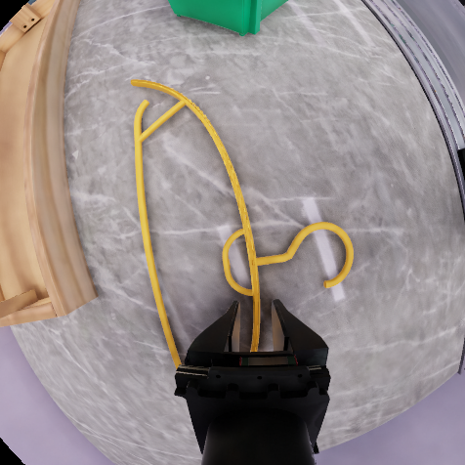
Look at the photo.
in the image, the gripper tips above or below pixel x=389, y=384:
Above.
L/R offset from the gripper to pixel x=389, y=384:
Right: 7.1 inches.
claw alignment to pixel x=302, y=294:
Right: 1.7 inches, up: 0.7 inches.
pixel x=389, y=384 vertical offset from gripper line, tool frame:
Down: 5.1 inches.
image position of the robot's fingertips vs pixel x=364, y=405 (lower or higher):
Higher.
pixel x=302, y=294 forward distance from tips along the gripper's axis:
0.2 inches.
